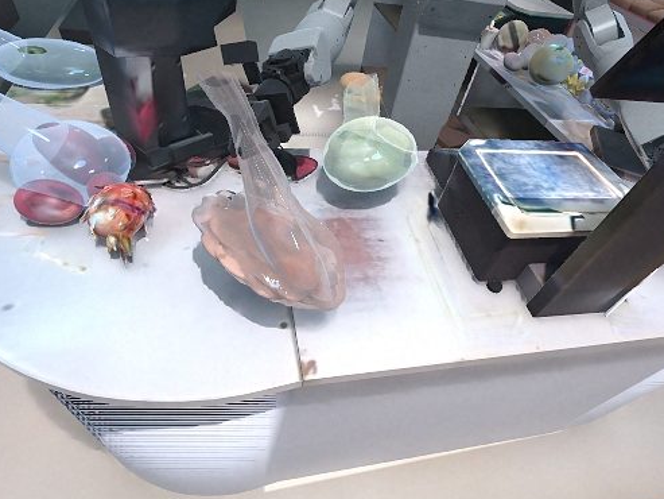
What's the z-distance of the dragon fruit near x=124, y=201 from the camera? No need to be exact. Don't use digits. Sixty-eight centimetres.
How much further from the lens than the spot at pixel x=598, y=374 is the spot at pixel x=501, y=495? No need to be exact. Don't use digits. Twenty-nine centimetres.
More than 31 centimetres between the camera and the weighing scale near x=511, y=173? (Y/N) Y.
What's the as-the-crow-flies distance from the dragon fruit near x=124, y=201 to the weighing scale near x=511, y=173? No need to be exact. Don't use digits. Seventy-five centimetres.
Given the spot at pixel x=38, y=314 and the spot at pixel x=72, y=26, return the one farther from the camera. The spot at pixel x=72, y=26.
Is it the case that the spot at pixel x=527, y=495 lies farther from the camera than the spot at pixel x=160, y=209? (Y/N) Y.
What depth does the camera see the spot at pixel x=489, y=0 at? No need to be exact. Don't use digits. Eighty-nine centimetres.
